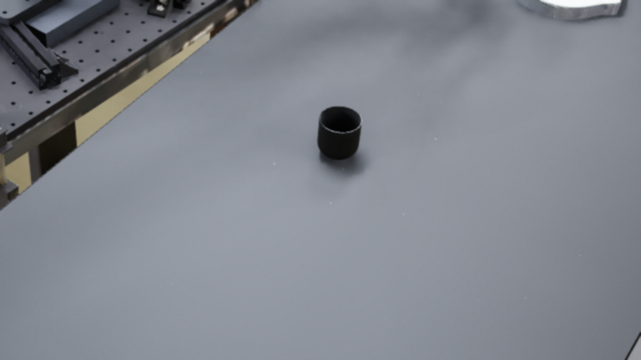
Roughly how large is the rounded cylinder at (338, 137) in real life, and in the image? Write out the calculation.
Real size ≈ 6.8 cm
Edge pixels: (337, 159), (341, 105)
Apparent size = sqrt((341 - 337)^2 + (159 - 105)^2) = 54 px
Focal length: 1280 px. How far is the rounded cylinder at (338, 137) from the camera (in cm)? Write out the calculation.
Depth = focal length * real size / apparent size = 1280 * 6.8 / 54 = 161.2 cm
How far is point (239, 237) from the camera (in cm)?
146.5
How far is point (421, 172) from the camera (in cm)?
157.3
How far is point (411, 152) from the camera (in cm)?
160.1
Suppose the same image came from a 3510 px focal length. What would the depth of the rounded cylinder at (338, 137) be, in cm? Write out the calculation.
Depth = focal length * real size / apparent size = 3510 * 6.8 / 54 = 442.0 cm
